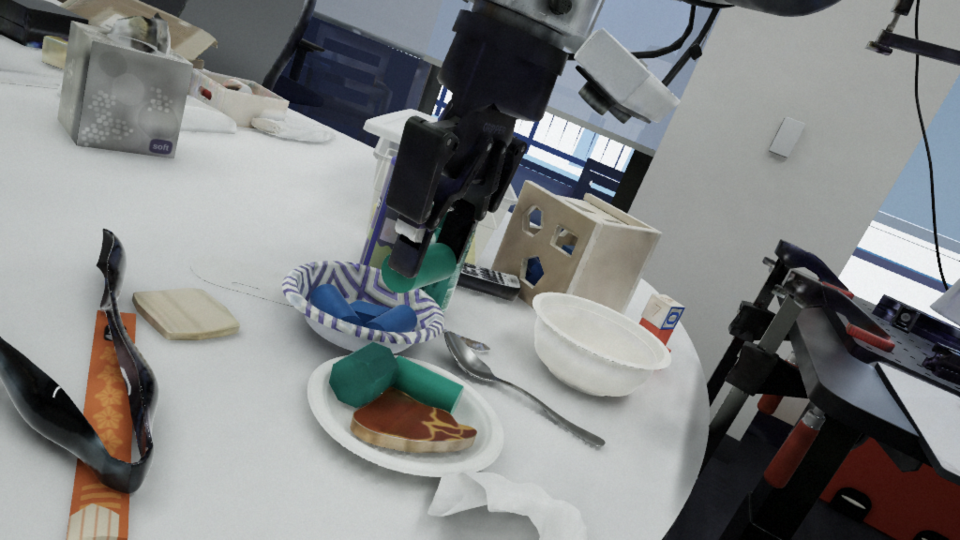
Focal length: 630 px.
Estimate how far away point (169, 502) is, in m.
0.342
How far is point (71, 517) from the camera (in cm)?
31.0
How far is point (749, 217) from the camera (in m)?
2.104
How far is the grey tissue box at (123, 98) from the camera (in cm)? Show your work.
True size ≈ 18.2 cm
Edges: (117, 150), (135, 15)
Size in pixels = √((135 − 117)² + (150 − 15)²) = 136 px
Distance = focal length × true size ÷ size in pixels = 630 × 18.2 ÷ 136 = 84.3 cm
